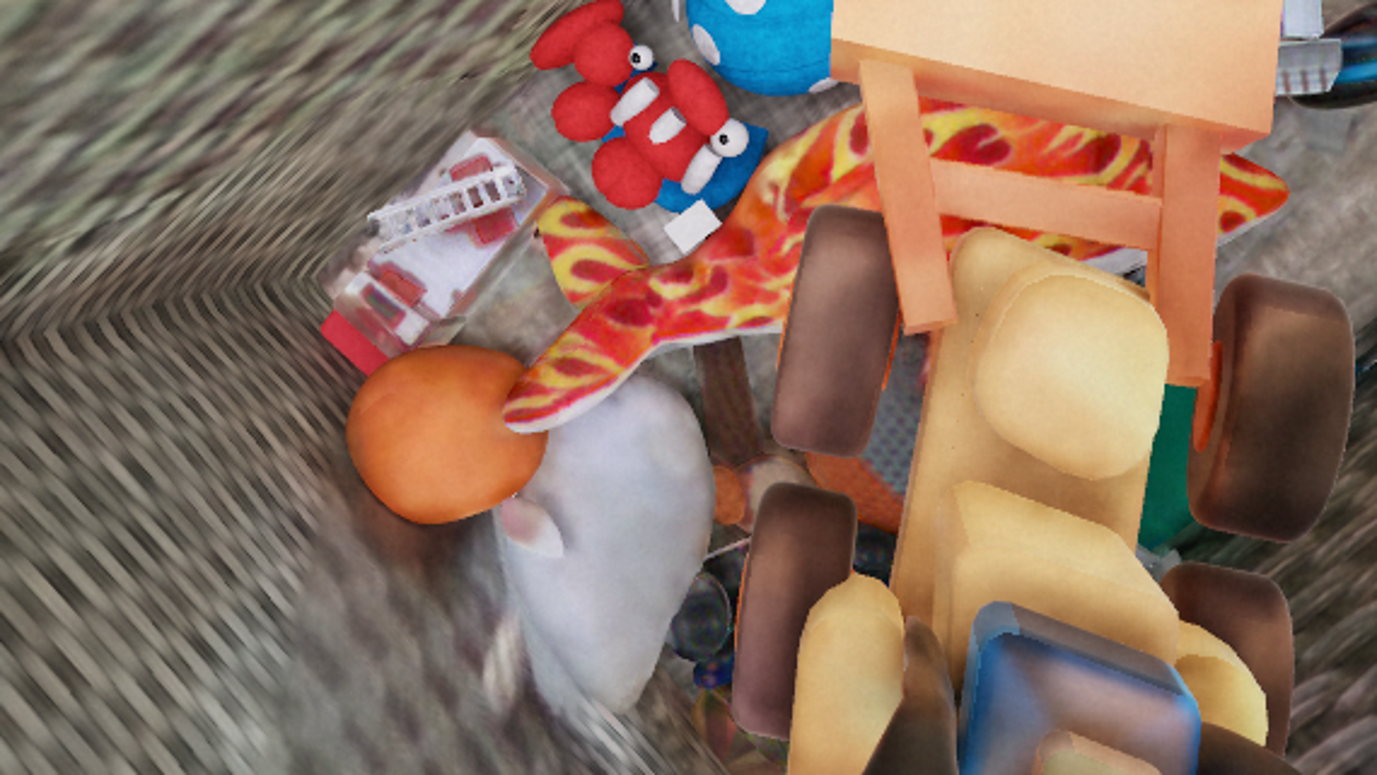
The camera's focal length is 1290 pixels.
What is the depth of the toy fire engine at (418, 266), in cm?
56.0
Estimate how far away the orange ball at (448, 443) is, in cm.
52.6
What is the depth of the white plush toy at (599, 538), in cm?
52.1
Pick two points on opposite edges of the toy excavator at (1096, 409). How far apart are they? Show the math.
True span ≈ 7.1 cm
Opposite edges: (778, 361), (1345, 448)
Span in the image = √((1345 - 778)² + (448 - 361)²) = 574 px
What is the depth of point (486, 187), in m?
0.533
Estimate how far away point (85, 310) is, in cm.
44.0
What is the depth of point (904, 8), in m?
0.163
